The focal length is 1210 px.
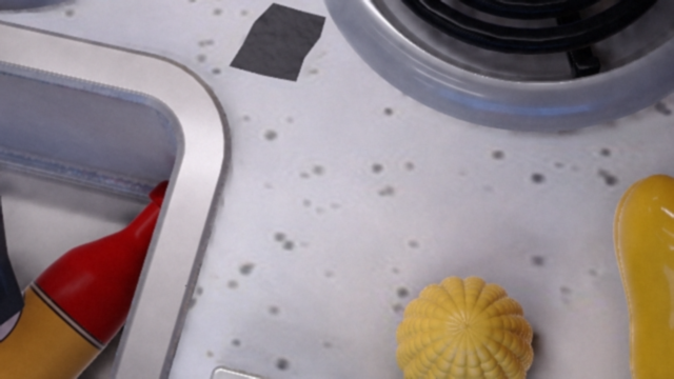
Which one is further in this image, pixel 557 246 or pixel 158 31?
pixel 158 31

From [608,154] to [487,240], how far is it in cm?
4.4

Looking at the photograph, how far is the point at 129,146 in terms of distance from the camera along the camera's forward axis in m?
0.41

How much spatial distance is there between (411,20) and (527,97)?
44 mm

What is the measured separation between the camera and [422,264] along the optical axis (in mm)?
347

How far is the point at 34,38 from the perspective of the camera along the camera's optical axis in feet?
1.22

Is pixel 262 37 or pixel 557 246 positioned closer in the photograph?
pixel 557 246

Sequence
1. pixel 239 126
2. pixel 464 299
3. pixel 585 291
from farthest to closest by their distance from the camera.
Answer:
pixel 239 126 > pixel 585 291 > pixel 464 299

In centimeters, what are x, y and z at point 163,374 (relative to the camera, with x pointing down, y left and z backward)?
(5.2, 4.9, -34.0)

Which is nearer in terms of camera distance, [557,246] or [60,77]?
[557,246]

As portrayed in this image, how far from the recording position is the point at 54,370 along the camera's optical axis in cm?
39.9

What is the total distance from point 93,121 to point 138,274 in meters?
0.06

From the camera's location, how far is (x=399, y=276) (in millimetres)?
346

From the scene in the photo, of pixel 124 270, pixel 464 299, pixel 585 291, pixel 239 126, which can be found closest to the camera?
pixel 464 299

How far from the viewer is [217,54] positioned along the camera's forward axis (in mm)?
370

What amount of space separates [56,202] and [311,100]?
0.13 metres

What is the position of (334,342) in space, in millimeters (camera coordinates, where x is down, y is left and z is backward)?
(43, 1, -342)

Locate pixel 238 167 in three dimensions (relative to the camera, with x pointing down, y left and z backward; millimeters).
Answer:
(-6, 29, -359)

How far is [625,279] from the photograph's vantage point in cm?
31.1

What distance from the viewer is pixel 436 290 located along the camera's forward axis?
12.47 inches

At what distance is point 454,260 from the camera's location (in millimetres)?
346

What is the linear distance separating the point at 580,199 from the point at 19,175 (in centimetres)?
21.3

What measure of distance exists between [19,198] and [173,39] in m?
0.11
